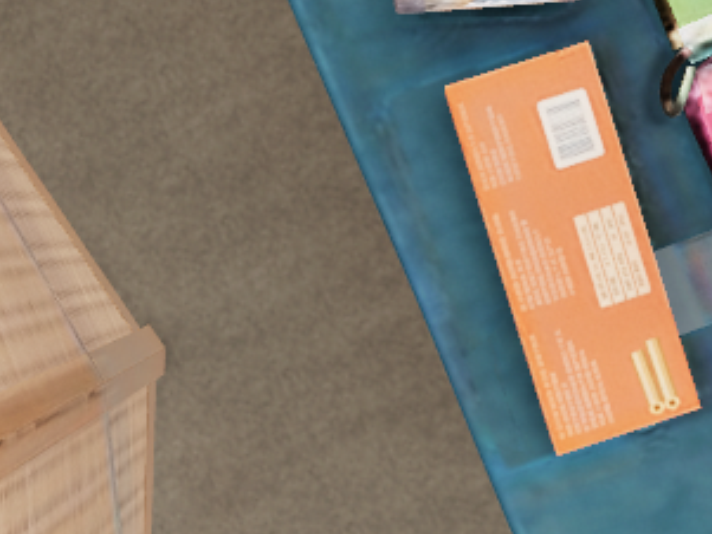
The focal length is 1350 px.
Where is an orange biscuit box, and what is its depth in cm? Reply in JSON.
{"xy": [535, 161], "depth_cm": 81.6}
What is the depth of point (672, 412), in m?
0.801
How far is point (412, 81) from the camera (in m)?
0.873
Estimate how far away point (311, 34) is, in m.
0.887
